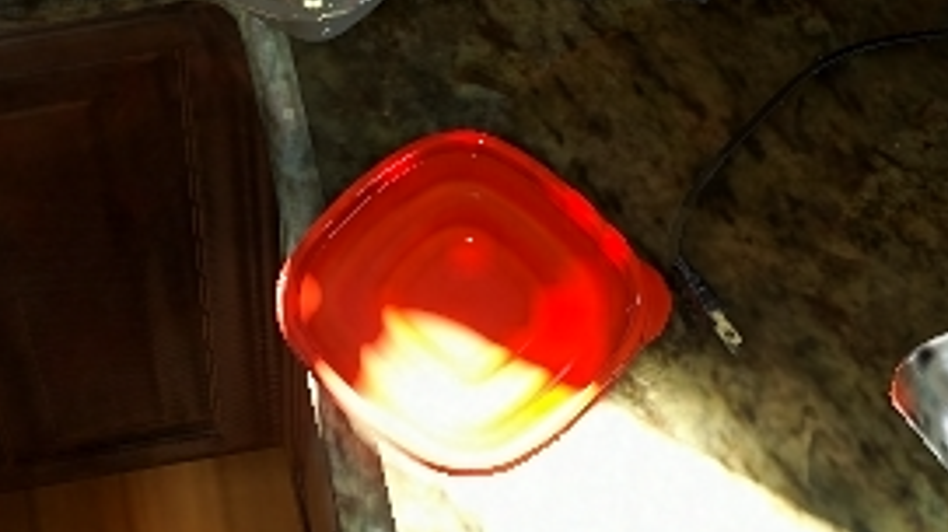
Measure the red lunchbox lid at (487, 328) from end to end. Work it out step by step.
True span: about 16.0 cm
Endpoints: (348, 189), (580, 421)
Span in pixels = sqrt((580 - 348)^2 + (421 - 189)^2) = 328 px
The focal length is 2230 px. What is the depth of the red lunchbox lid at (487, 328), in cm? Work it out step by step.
Distance from the camera = focal length * true span / span in pixels = 2230 * 16.0 / 328 = 108.8 cm
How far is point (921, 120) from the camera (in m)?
1.12
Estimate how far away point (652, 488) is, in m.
1.03
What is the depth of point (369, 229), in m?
1.09
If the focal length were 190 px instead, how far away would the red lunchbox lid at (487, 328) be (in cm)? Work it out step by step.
Distance from the camera = focal length * true span / span in pixels = 190 * 16.0 / 328 = 9.3 cm
